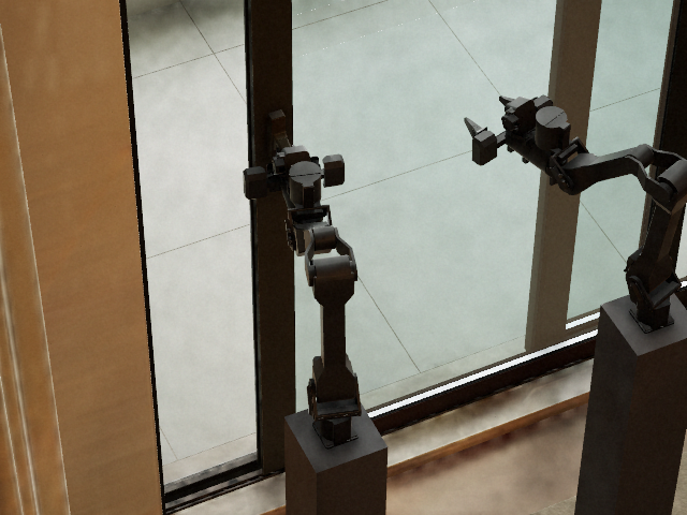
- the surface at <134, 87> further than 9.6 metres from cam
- No.
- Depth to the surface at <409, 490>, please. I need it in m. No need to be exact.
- Around 5.3 metres.
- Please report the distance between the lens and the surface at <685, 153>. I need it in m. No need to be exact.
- Around 5.1 metres.
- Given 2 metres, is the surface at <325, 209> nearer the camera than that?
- No.
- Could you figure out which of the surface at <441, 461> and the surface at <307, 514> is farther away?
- The surface at <441, 461>.
